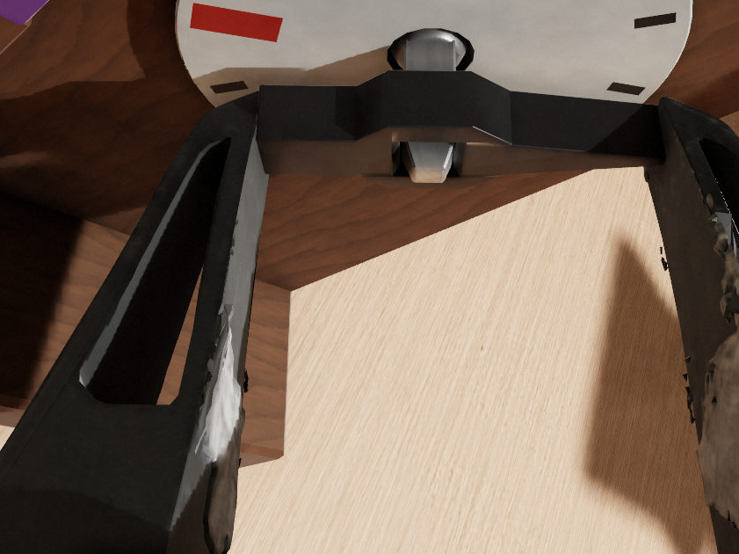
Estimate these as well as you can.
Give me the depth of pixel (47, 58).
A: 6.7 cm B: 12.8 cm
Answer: B
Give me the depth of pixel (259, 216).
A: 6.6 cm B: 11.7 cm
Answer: B
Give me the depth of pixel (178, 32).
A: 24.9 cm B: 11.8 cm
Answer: B
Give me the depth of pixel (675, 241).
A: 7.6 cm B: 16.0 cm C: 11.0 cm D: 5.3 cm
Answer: C
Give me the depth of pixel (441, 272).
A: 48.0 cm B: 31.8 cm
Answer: B
